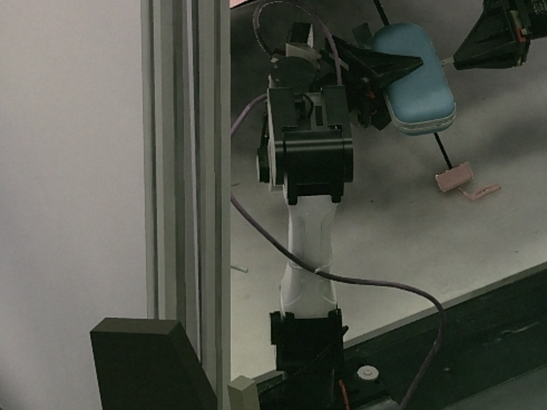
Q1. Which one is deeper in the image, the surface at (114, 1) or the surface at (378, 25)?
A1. Farther: the surface at (378, 25)

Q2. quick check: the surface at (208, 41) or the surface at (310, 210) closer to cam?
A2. Pretty sure it's the surface at (208, 41).

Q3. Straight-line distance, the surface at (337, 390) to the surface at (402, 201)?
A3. ~0.41 meters

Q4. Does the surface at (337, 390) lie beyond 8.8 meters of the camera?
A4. No.

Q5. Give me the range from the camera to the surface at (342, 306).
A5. Depth: 3.94 meters.

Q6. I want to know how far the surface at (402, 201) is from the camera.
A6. Around 4.11 meters.

